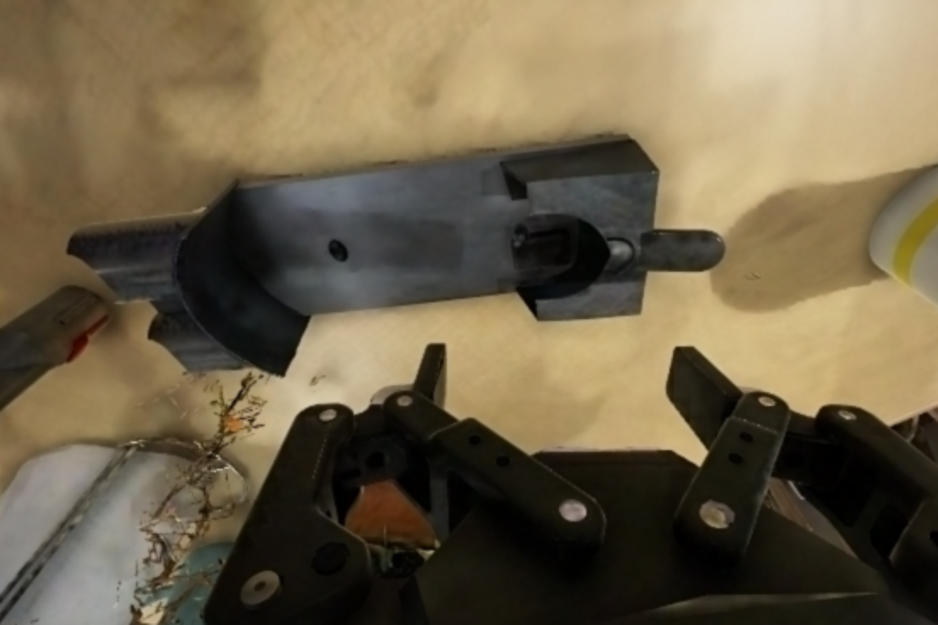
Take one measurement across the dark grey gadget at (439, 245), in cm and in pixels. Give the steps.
Physical size: about 29.3 cm
Edge pixels: (117, 303), (655, 208)
Size in pixels = sqrt((655 - 117)^2 + (303 - 208)^2) = 546 px
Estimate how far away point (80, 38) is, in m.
0.213
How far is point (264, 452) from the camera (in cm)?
41.8
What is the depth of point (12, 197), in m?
0.260
